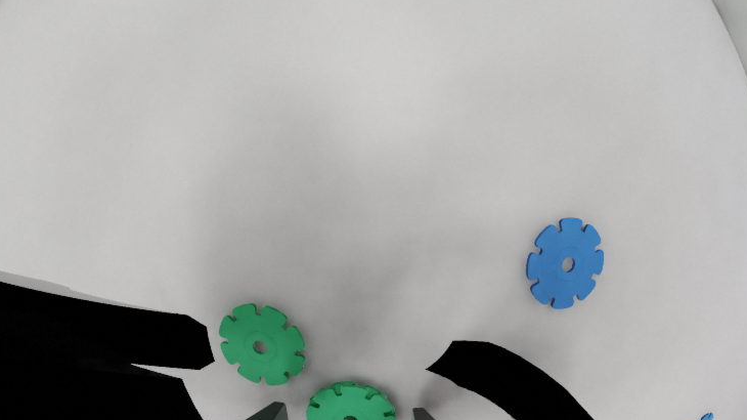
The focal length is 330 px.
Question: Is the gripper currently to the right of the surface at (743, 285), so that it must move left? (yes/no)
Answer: no

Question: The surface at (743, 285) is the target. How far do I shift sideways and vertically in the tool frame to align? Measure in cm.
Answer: Go 22.7 centimetres right and 2.9 centimetres up.

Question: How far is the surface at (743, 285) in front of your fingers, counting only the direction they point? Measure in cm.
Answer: 0.6 centimetres or so.

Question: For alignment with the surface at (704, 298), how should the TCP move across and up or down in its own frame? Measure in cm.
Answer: Go 17.7 centimetres right and 2.9 centimetres up.

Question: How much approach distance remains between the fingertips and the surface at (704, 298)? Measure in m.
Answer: 0.005 metres or so.

